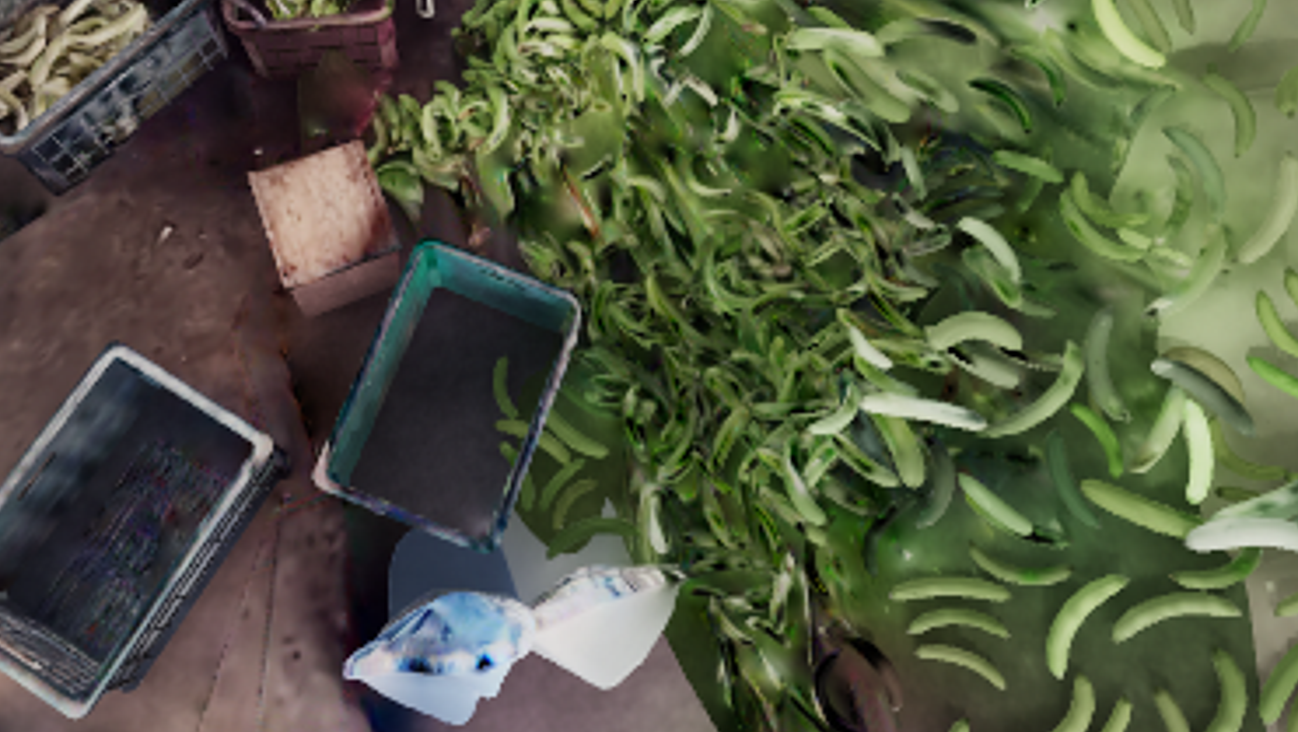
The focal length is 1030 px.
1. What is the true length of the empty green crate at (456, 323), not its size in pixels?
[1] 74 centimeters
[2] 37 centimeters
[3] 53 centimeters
[3] 53 centimeters
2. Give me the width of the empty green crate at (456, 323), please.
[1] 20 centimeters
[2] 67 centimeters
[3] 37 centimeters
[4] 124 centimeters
[3] 37 centimeters
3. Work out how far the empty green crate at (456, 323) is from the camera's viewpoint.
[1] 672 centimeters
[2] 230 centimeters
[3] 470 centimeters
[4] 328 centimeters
[2] 230 centimeters
